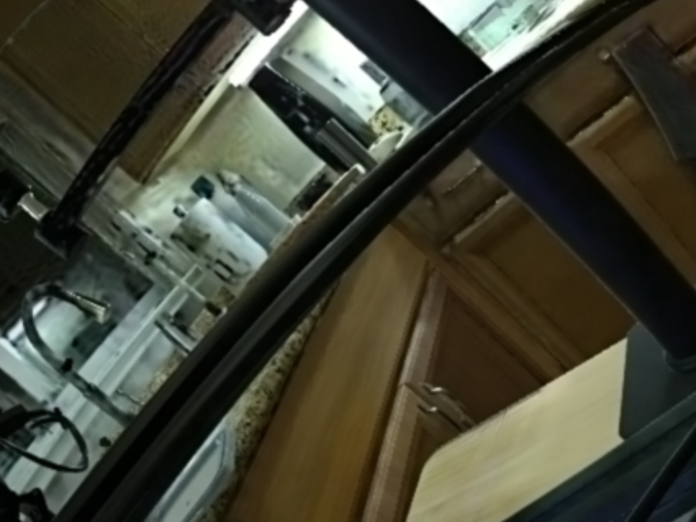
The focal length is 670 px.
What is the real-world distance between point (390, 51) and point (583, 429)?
0.202m

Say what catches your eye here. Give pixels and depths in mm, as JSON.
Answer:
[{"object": "container lid", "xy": [169, 519], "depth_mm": 731}]

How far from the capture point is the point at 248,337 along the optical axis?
0.356 feet

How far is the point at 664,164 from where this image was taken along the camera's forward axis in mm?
1316

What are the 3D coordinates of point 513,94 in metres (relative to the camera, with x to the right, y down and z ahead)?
(0.043, -0.046, 0.176)

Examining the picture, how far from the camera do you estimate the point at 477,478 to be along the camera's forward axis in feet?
1.186

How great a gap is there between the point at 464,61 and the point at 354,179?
125.9 cm

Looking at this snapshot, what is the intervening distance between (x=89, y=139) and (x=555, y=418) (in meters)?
1.921

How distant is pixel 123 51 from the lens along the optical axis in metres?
1.818

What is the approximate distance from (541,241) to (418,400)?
22.40 inches

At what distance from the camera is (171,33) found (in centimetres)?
176.6

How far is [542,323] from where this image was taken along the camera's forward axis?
5.091 feet

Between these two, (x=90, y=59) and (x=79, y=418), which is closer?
(x=79, y=418)

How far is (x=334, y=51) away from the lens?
199.9cm

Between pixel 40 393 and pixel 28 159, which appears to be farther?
pixel 28 159

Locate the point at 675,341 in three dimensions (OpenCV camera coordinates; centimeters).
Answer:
(13.7, 3.1, 25.8)

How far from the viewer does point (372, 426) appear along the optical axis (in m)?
0.974

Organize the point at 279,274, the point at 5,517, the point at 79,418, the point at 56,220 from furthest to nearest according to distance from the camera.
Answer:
the point at 79,418 > the point at 5,517 > the point at 56,220 > the point at 279,274
